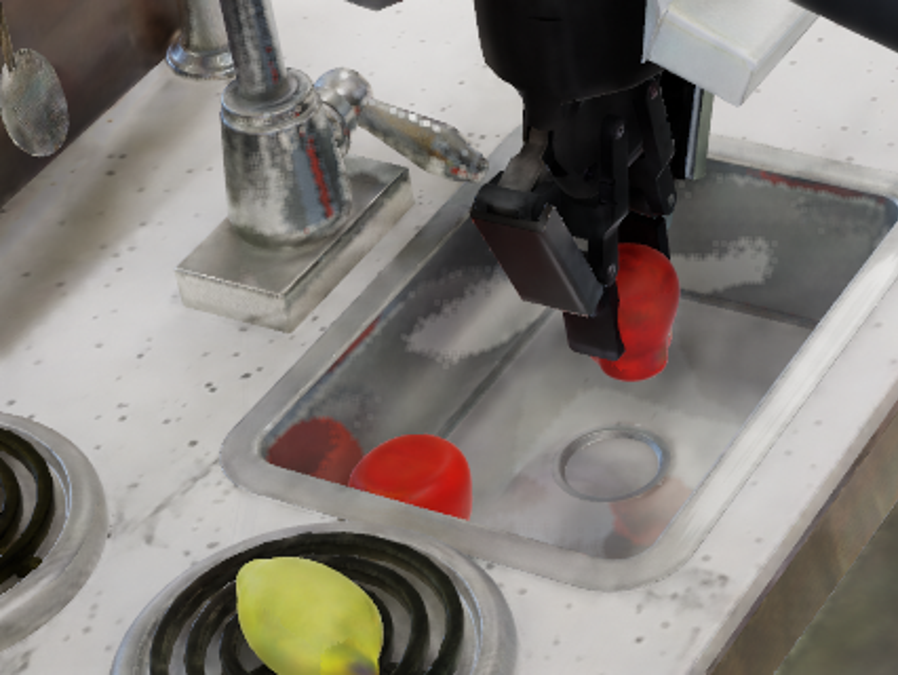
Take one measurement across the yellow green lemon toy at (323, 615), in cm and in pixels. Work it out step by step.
Real size ≈ 4.5 cm
Edge pixels: (238, 615), (378, 615)
Apparent size = 378 − 238 = 140 px
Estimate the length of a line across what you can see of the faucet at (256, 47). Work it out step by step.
Real size ≈ 1.8 cm
Edge pixels: (231, 53), (280, 42)
Apparent size = √((280 − 231)² + (53 − 42)²) = 50 px
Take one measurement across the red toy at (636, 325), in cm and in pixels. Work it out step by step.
Real size ≈ 5.0 cm
Edge pixels: (623, 381), (655, 251)
Apparent size = √((655 − 623)² + (381 − 251)²) = 134 px
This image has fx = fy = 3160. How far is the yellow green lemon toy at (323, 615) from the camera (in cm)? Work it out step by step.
Depth = focal length × real size / apparent size = 3160 × 4.5 / 140 = 101.6 cm
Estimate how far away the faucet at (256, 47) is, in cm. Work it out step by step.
Depth = focal length × real size / apparent size = 3160 × 1.8 / 50 = 113.8 cm
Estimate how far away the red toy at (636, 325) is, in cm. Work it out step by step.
Depth = focal length × real size / apparent size = 3160 × 5.0 / 134 = 117.9 cm
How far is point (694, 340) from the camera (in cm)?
125.8
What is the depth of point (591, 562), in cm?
105.9
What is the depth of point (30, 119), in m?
1.18
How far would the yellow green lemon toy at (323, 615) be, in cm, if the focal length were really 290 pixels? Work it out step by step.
Depth = focal length × real size / apparent size = 290 × 4.5 / 140 = 9.3 cm
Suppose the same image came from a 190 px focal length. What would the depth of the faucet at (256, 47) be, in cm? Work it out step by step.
Depth = focal length × real size / apparent size = 190 × 1.8 / 50 = 6.8 cm
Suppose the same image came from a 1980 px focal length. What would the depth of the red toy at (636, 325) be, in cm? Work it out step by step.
Depth = focal length × real size / apparent size = 1980 × 5.0 / 134 = 73.9 cm
